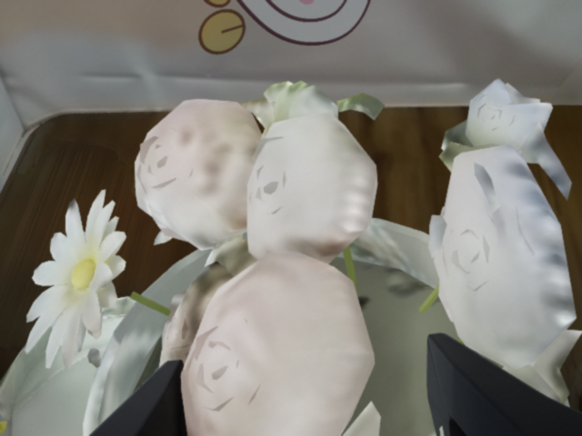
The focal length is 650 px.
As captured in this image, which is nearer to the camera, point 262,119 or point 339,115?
point 262,119

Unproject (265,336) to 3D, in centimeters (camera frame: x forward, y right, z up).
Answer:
(9.4, -0.4, -1.7)

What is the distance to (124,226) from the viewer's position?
0.523 m

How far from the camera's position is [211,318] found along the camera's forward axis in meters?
0.104

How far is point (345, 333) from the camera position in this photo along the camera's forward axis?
0.093 metres

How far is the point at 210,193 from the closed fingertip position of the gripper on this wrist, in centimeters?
3.7

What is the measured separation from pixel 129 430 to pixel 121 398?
0.170ft

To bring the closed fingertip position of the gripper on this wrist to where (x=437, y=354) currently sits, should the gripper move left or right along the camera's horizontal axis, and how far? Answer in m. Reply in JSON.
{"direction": "right", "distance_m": 0.021}

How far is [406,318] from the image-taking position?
5.40 inches

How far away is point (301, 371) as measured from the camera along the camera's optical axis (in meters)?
0.091

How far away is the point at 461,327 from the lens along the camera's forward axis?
0.351 ft

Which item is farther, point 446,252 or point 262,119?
point 262,119

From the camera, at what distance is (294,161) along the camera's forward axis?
10.4cm

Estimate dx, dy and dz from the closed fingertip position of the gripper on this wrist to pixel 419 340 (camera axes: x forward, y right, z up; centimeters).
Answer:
(1.9, 2.4, 0.3)

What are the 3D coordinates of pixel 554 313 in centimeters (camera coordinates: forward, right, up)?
(9.8, 4.0, -1.5)

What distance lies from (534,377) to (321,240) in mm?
39

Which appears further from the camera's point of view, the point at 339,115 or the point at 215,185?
the point at 339,115

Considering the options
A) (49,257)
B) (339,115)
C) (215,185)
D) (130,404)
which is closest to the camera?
(130,404)

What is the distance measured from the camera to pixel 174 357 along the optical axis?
119 millimetres

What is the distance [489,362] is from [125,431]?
0.051 m

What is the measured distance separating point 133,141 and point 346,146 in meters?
0.516

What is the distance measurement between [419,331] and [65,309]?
7.1 cm

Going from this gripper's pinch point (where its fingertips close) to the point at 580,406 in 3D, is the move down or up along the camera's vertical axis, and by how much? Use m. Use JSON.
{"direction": "down", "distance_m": 0.089}

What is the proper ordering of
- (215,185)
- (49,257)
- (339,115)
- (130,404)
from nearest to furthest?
(130,404), (215,185), (49,257), (339,115)

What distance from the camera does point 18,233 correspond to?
52.5 centimetres

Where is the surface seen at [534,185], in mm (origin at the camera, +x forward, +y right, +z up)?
(108, 41, 5)

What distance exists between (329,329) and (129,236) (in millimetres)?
444
